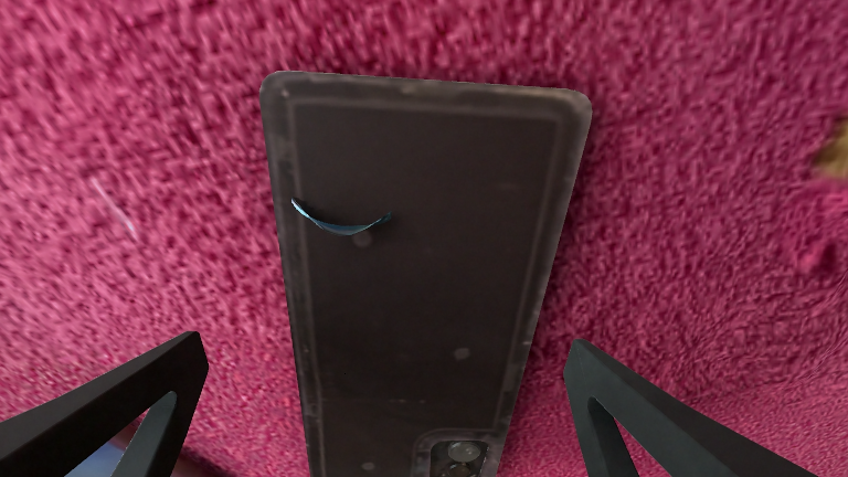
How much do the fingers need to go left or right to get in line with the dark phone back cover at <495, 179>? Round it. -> 3 cm to the right
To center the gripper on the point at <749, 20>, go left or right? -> right
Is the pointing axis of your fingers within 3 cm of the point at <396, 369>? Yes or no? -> yes
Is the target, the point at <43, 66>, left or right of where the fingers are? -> left
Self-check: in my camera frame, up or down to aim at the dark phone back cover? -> up
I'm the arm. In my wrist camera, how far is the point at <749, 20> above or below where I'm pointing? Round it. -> 8 cm up
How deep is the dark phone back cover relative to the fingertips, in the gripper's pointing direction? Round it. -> 1 cm
